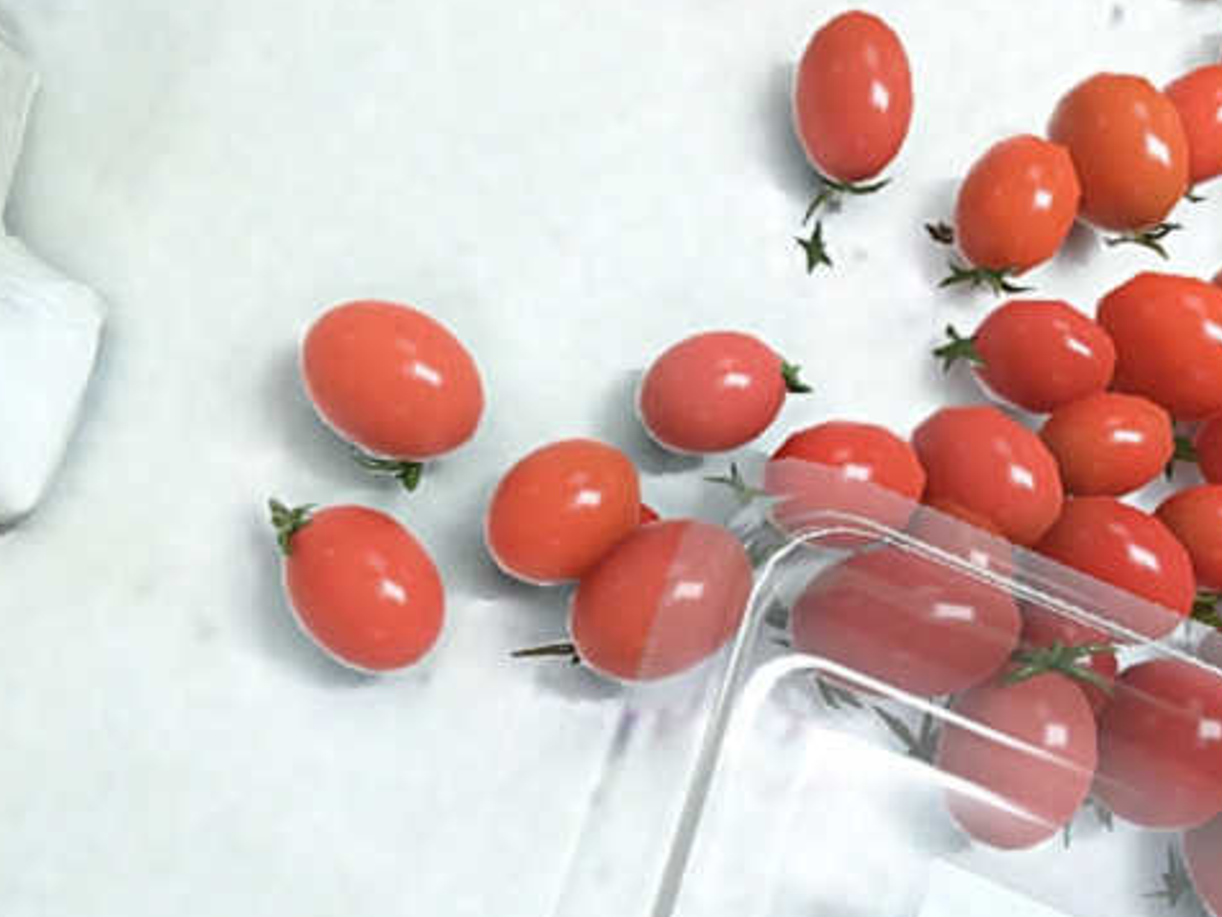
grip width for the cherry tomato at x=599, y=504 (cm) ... 3
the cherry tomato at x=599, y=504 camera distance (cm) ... 15
